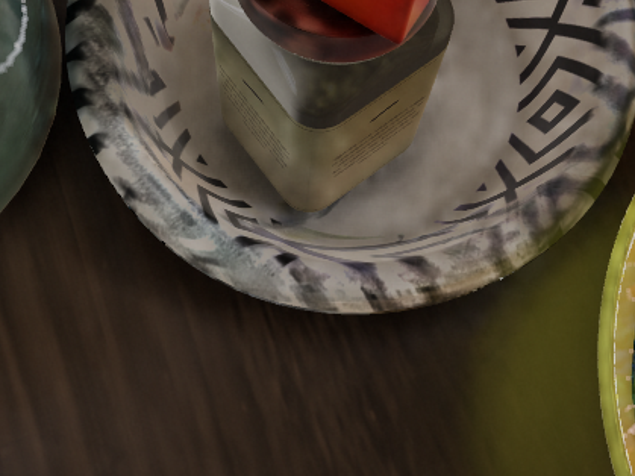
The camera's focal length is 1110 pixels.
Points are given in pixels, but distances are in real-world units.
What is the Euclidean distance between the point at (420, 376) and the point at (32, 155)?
About 121 mm.
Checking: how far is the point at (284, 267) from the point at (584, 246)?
About 96 mm.
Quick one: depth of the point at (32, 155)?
About 300 mm.
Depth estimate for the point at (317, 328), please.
About 306 mm.
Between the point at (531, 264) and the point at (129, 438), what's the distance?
About 120 mm.
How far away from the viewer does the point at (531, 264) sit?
About 314 mm.
